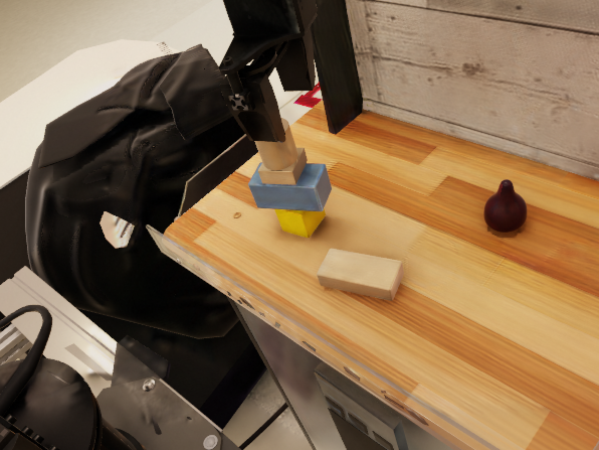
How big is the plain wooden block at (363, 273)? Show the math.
Real span ≈ 6.4 cm
Edges: (320, 265), (400, 281)
Apparent span = √((400 − 320)² + (281 − 265)²) = 82 px
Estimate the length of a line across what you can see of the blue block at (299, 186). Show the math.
Real span ≈ 6.9 cm
Edges: (248, 186), (331, 187)
Apparent span = √((331 − 248)² + (187 − 186)²) = 83 px
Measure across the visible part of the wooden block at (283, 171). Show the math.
Real span ≈ 3.9 cm
Edges: (262, 181), (306, 162)
Apparent span = √((306 − 262)² + (181 − 162)²) = 48 px
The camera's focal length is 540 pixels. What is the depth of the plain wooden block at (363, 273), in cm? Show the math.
Distance from the camera = focal length × real span / apparent span = 540 × 6.4 / 82 = 42.1 cm
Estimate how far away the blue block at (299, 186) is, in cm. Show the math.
Distance from the camera = focal length × real span / apparent span = 540 × 6.9 / 83 = 44.9 cm
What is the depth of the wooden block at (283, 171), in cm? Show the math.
Distance from the camera = focal length × real span / apparent span = 540 × 3.9 / 48 = 43.9 cm
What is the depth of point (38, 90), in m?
0.900
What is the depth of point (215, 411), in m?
0.950
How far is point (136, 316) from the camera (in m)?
0.717
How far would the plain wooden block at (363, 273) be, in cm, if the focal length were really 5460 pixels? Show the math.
Distance from the camera = focal length × real span / apparent span = 5460 × 6.4 / 82 = 426.1 cm
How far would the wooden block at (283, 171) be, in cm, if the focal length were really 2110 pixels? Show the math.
Distance from the camera = focal length × real span / apparent span = 2110 × 3.9 / 48 = 171.4 cm
